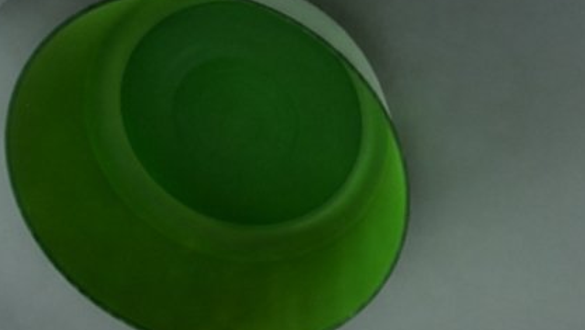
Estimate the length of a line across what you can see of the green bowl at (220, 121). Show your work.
Real span ≈ 11.9 cm
Edges: (28, 230), (388, 110)
Apparent span = √((388 − 28)² + (230 − 110)²) = 379 px
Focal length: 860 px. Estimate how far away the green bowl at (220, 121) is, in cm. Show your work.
Distance from the camera = focal length × real span / apparent span = 860 × 11.9 / 379 = 27.0 cm
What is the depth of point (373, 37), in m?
0.262
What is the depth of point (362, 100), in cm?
27.1
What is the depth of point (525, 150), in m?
0.269
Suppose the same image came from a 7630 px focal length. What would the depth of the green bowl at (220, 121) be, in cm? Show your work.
Distance from the camera = focal length × real span / apparent span = 7630 × 11.9 / 379 = 239.6 cm
